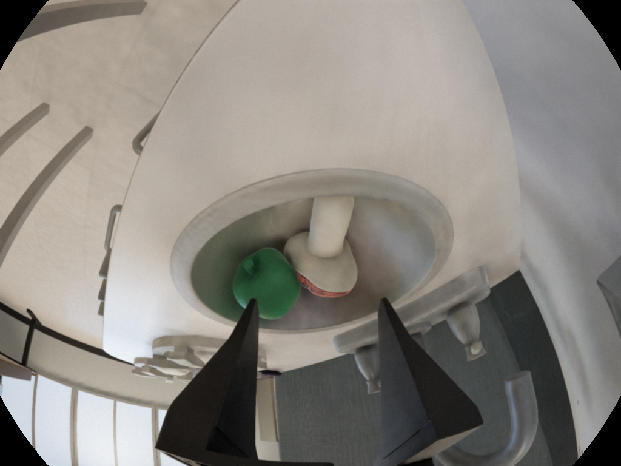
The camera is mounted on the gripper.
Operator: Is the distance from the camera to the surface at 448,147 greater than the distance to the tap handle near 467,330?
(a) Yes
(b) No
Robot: b
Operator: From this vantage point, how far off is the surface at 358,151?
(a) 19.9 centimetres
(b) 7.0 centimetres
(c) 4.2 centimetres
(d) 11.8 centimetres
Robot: b
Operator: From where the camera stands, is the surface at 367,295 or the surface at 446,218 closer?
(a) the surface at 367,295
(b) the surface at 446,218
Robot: b
